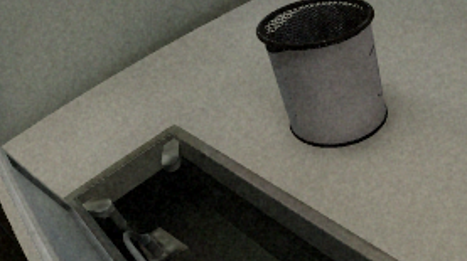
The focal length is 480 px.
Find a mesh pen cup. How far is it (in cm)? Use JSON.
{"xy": [304, 66], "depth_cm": 34.0}
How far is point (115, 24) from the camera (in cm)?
59.3
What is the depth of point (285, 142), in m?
0.41
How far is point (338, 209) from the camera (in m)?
0.33
